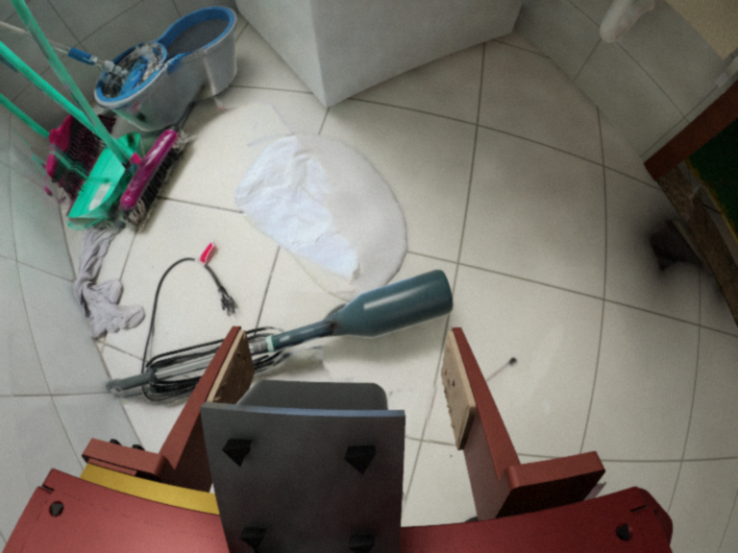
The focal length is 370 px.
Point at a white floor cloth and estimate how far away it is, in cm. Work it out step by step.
Position in the image: (318, 187)
Edge pixels: (291, 255), (372, 165)
Size in pixels = sqrt((372 - 291)^2 + (255 - 165)^2) = 121 px
True size ≈ 30.1 cm
Depth = focal length * true size / size in pixels = 370 * 30.1 / 121 = 92.0 cm
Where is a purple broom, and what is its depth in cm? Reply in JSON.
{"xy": [145, 184], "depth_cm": 82.8}
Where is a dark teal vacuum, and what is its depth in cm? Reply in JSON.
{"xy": [424, 307], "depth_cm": 70.9}
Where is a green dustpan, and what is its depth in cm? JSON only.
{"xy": [107, 162], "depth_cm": 90.3}
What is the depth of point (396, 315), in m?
0.71
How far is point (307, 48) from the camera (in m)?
0.75
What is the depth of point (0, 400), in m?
0.39
